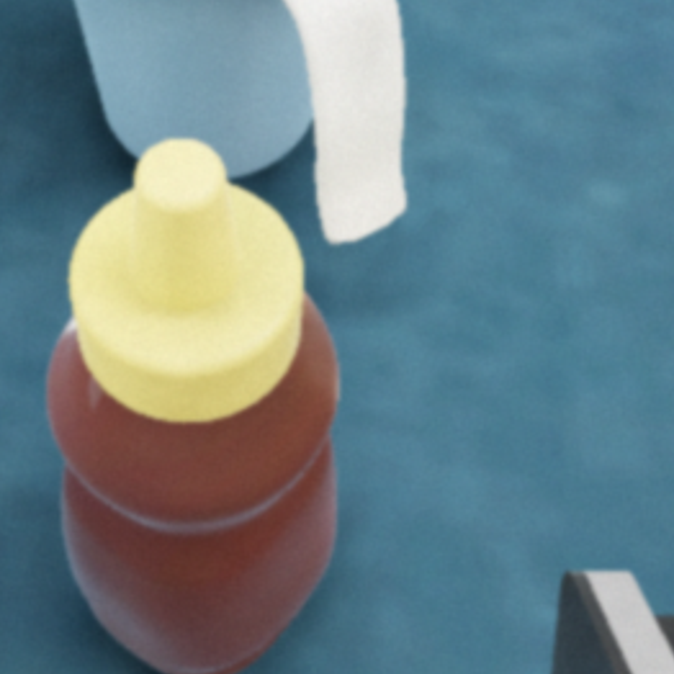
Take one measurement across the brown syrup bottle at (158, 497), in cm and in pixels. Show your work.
Physical span: about 5.8 cm
Edges: (62, 508), (336, 477)
Span in the image = sqrt((336 - 62)^2 + (508 - 477)^2) = 276 px
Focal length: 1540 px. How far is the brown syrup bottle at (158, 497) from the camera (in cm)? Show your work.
Depth = focal length * physical span / span in the image = 1540 * 5.8 / 276 = 32.4 cm
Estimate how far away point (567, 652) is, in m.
0.170
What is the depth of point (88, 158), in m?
0.435
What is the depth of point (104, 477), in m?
0.277
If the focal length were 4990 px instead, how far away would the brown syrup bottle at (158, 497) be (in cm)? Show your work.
Depth = focal length * physical span / span in the image = 4990 * 5.8 / 276 = 104.9 cm
